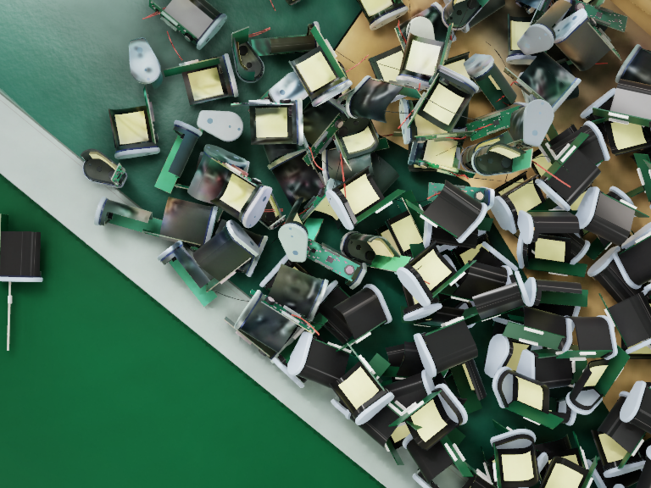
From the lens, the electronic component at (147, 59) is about 76.0 cm away.
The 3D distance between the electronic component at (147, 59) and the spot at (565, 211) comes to 35.4 cm.
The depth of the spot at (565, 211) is 78.3 cm.
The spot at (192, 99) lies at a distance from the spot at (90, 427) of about 28.3 cm.
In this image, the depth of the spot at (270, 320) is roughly 76.1 cm.
